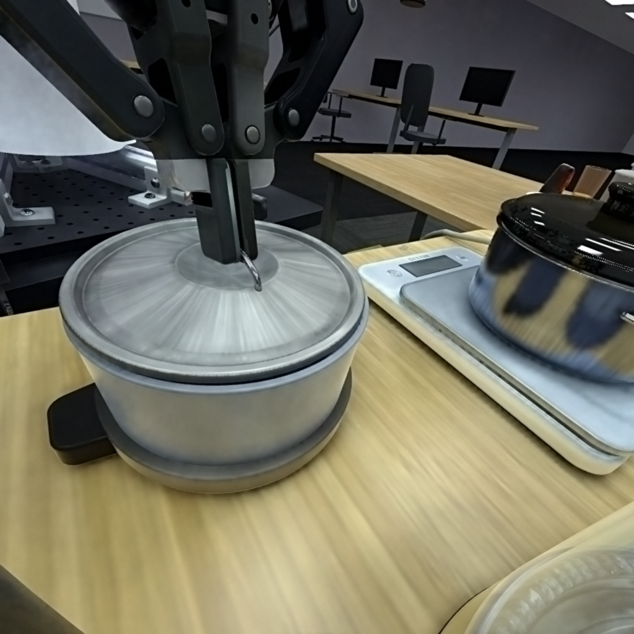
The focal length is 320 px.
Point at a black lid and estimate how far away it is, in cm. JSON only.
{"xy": [600, 253], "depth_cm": 14.7}
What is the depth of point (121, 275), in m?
0.130
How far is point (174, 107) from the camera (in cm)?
9.9
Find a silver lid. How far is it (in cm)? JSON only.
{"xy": [127, 303], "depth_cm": 11.7}
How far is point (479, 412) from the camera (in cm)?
18.5
